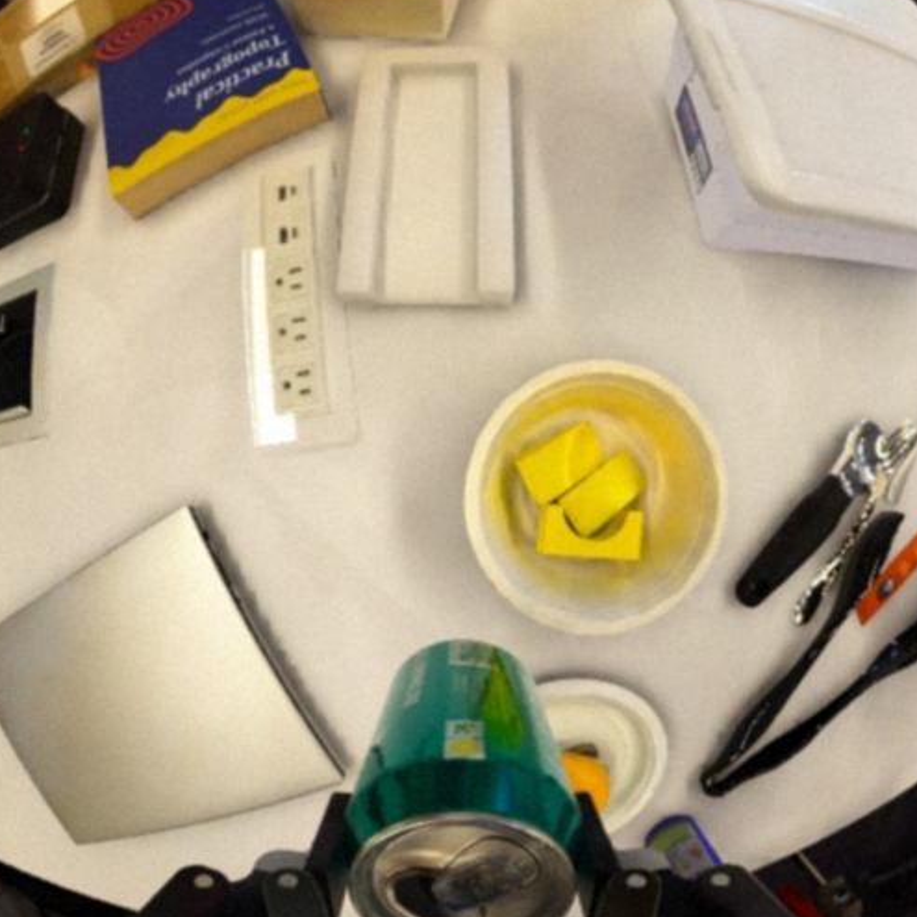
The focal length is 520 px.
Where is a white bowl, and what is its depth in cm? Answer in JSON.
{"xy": [628, 415], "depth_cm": 31.5}
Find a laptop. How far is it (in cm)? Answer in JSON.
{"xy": [117, 690], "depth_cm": 30.9}
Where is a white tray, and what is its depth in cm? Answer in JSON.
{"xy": [434, 188], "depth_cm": 33.2}
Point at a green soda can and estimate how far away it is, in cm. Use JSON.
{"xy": [438, 845], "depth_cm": 9.3}
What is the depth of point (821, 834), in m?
0.32
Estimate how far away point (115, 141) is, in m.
0.30
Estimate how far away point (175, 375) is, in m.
0.34
